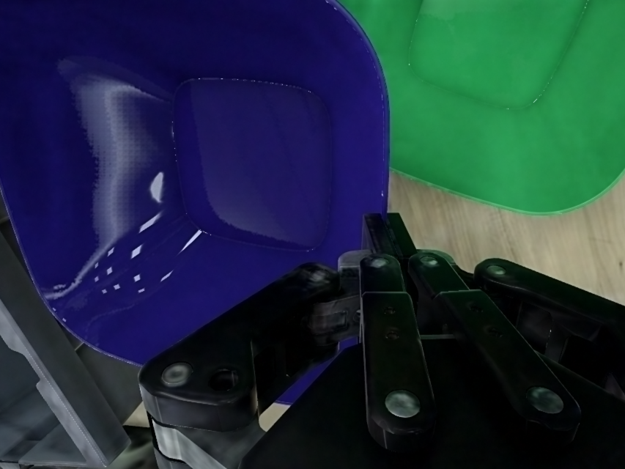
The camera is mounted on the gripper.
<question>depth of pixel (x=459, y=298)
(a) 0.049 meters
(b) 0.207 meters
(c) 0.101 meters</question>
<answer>c</answer>
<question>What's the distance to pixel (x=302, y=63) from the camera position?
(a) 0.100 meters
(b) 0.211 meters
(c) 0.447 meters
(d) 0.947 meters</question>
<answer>b</answer>
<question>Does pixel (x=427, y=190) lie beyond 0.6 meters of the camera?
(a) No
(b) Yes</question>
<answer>a</answer>
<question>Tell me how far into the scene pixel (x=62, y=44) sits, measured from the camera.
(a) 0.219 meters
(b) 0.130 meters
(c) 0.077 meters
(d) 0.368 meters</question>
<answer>a</answer>
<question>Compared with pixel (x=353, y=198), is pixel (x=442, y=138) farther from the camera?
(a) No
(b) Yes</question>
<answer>b</answer>
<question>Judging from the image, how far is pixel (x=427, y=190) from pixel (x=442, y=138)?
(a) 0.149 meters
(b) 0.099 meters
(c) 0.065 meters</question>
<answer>c</answer>
